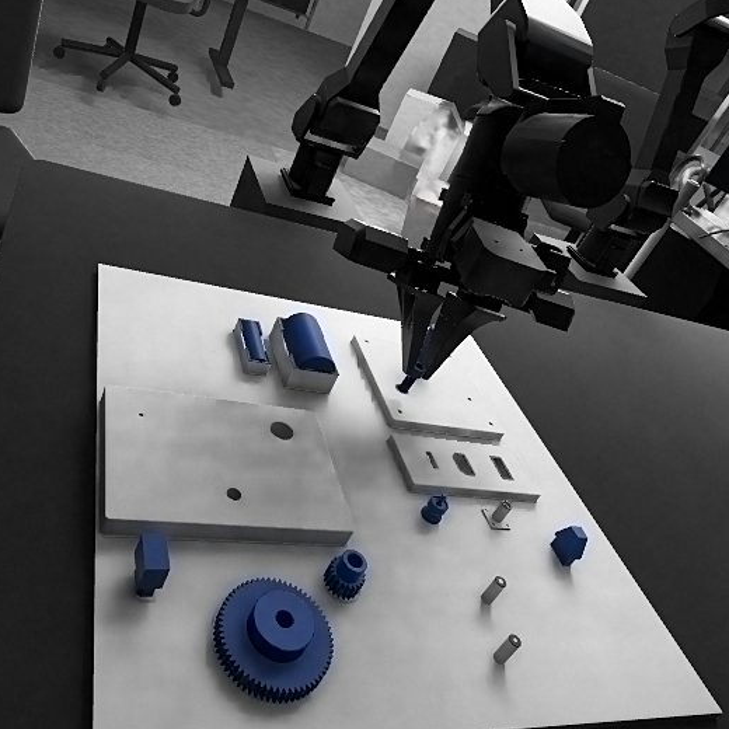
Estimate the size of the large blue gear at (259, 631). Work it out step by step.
Physical span ≈ 6.1 cm
Endpoints: (221, 604), (323, 676)
Apparent span = √((323 − 221)² + (676 − 604)²) = 125 px
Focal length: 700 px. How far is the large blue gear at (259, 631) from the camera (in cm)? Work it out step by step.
Distance from the camera = focal length × physical span ÷ apparent span = 700 × 6.1 ÷ 125 = 34.2 cm
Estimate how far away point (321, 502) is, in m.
0.436
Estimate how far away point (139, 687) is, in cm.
31.8
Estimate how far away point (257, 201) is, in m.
0.878
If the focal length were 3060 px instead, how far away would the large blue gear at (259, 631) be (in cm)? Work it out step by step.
Distance from the camera = focal length × physical span ÷ apparent span = 3060 × 6.1 ÷ 125 = 149.3 cm
